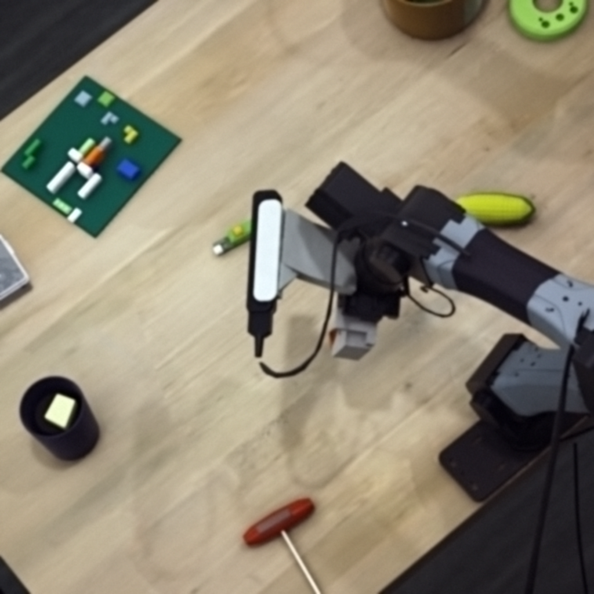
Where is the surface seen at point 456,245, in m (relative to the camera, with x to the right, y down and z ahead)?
(0.144, -0.047, 1.689)

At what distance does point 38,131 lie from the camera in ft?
7.467

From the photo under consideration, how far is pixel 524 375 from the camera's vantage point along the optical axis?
183.9cm

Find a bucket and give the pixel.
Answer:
(407, 16)

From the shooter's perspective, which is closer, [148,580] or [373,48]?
[148,580]

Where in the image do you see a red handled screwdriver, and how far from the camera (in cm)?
[260,531], 201.2 cm

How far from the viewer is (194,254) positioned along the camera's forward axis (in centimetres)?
218.1

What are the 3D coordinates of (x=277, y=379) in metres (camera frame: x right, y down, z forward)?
(-0.022, 0.093, 2.102)

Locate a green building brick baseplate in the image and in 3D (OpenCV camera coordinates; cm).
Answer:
(61, 169), at (-28.3, -15.3, 224.9)

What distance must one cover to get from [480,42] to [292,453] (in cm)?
55.7

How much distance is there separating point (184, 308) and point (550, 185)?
44.4 cm

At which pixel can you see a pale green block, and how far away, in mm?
[60, 413], 2031 mm

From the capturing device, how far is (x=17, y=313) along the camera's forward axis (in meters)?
2.183

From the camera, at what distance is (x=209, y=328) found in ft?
7.021

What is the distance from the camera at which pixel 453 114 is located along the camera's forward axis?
2.207 m

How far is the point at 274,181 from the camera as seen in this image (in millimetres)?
2205

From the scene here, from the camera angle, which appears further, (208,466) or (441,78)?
(441,78)

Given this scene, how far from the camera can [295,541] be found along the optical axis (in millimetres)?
2022

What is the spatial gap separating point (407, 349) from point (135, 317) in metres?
0.319

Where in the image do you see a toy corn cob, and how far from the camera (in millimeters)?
(501,213), 2114 millimeters

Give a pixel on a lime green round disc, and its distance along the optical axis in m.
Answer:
[564,18], 2.216 m

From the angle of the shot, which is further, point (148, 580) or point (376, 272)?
point (148, 580)

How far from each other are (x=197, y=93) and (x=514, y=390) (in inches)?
24.72
